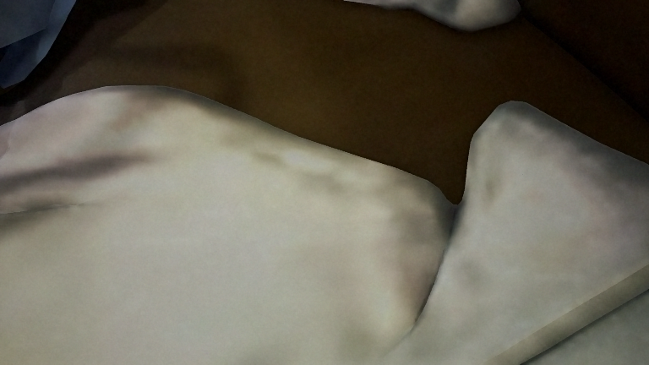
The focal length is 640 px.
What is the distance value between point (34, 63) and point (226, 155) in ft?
0.375

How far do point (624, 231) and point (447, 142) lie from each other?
66 mm

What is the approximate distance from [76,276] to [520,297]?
3.54 inches

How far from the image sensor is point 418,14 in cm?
23.2

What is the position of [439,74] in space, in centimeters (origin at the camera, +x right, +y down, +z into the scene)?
(3.7, -3.5, 20.4)

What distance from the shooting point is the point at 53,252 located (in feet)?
0.437

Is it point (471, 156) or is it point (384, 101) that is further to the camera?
point (384, 101)

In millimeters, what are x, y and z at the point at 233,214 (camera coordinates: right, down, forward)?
(-21, 7, 150)

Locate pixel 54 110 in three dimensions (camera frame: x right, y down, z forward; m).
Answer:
(-0.069, -0.019, 0.163)

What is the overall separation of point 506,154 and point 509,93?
0.179 ft

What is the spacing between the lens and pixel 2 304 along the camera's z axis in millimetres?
123

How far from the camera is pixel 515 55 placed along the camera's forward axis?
0.671 ft

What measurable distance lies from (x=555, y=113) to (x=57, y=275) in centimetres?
13.7

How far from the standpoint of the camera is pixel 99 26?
10.53 inches

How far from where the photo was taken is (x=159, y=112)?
0.534 ft

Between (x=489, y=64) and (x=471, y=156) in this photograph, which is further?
(x=489, y=64)

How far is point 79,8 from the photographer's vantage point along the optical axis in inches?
11.17

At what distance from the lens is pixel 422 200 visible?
0.159 metres

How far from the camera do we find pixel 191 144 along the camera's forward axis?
0.522 ft

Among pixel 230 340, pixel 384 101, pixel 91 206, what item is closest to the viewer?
pixel 230 340

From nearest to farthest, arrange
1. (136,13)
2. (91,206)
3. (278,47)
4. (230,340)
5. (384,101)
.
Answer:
1. (230,340)
2. (91,206)
3. (384,101)
4. (278,47)
5. (136,13)

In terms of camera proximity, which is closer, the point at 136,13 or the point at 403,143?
the point at 403,143

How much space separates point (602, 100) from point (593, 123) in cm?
1.1
